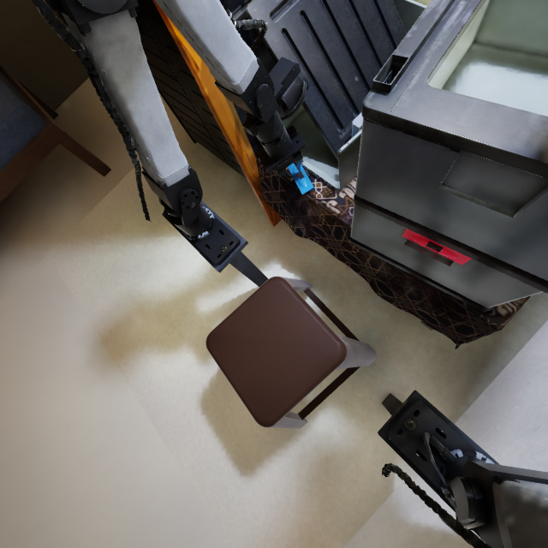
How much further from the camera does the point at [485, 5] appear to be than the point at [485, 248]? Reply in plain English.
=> 5.4 centimeters, approximately.
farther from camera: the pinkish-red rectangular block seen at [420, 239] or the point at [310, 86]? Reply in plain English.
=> The point at [310, 86].
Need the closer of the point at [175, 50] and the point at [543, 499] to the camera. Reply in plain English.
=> It looks like the point at [543, 499] is nearer.
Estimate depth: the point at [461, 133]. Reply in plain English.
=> Roughly 24.2 centimeters.
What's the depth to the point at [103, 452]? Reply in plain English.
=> Roughly 105.3 centimeters from the viewpoint.
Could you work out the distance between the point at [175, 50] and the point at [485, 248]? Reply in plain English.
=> roughly 87.8 centimeters
